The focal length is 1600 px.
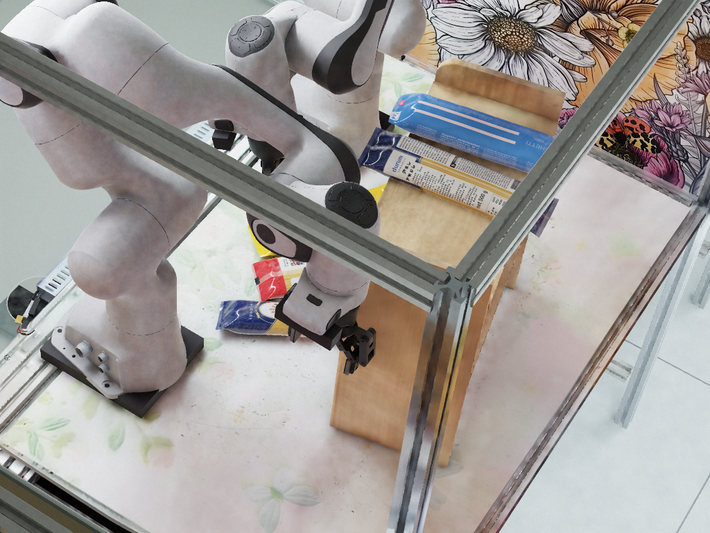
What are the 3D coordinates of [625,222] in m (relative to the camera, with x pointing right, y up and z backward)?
(0.488, 0.080, -2.897)

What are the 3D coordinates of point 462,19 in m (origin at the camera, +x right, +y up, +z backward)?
(0.203, 0.467, -3.041)

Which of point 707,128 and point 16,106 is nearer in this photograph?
point 16,106

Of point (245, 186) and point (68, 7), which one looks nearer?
point (245, 186)

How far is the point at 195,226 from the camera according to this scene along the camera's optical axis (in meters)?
2.834

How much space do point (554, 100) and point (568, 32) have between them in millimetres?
535

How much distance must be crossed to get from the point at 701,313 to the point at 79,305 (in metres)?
1.738

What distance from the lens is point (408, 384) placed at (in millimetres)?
2416

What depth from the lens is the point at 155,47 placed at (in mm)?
2052

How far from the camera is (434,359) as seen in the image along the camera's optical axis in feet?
5.245

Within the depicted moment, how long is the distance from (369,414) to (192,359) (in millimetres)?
322

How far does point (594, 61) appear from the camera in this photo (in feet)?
9.596

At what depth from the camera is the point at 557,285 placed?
2795 mm

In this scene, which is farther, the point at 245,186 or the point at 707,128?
the point at 707,128

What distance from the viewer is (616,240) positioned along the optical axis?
2869 millimetres

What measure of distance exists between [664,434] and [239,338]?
4.180ft

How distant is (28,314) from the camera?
105.01 inches
